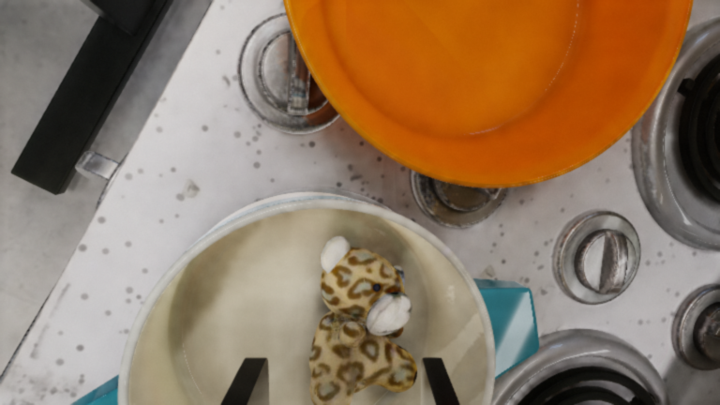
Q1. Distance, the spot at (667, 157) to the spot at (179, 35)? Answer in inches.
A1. 27.3

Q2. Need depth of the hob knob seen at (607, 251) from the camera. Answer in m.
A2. 0.241

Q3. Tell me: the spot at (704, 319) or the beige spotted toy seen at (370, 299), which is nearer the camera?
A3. beige spotted toy seen at (370, 299)

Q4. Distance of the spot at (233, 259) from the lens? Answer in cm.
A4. 19.4

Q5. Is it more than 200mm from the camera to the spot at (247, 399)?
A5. no

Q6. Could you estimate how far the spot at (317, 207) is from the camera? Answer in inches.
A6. 5.6

